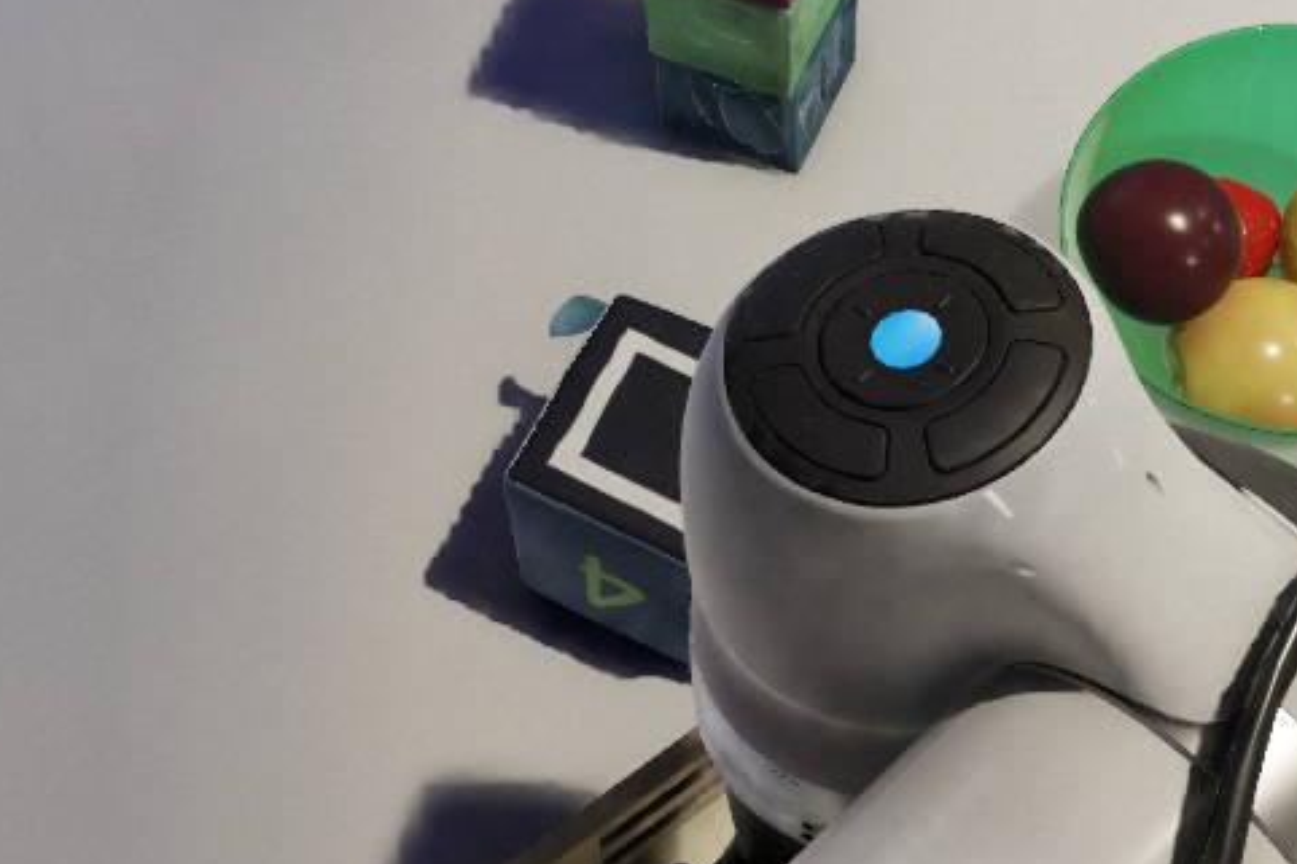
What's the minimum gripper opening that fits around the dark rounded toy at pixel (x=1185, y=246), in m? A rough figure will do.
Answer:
0.05 metres
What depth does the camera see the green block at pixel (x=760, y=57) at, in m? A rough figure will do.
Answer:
1.06 metres
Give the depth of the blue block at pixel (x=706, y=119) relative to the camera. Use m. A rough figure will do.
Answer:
1.12 metres
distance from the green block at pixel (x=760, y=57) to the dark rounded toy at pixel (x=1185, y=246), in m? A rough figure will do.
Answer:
0.16 metres
